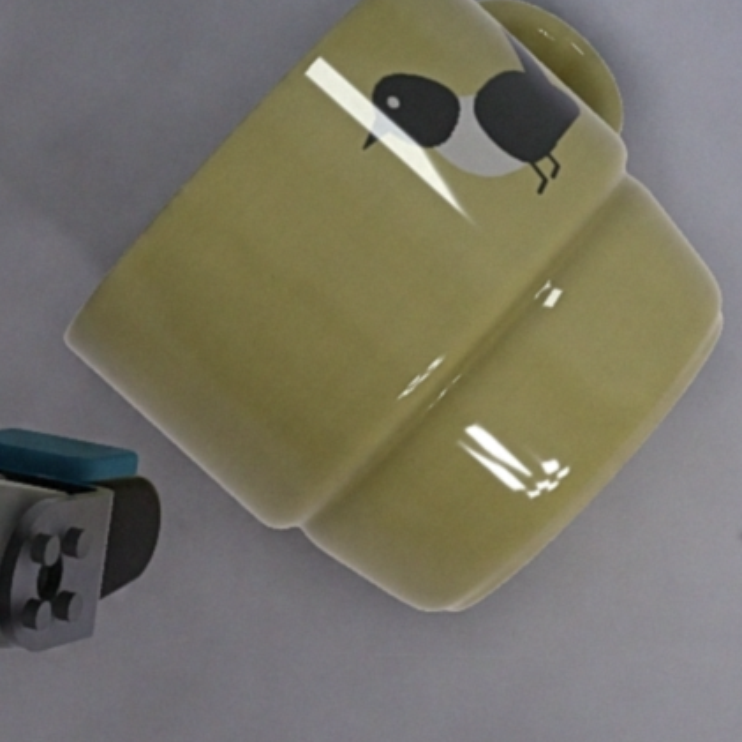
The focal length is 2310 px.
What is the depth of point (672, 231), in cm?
35.9
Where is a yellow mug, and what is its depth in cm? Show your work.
Pixel: (415, 365)
Opposite edges: (244, 118), (623, 463)
Apparent span = sqrt((623 - 244)**2 + (463 - 118)**2) = 513 px
Physical span ~ 7.5 cm
Distance = focal length * physical span / apparent span = 2310 * 7.5 / 513 = 33.8 cm
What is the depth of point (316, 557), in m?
0.41
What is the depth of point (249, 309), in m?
0.33
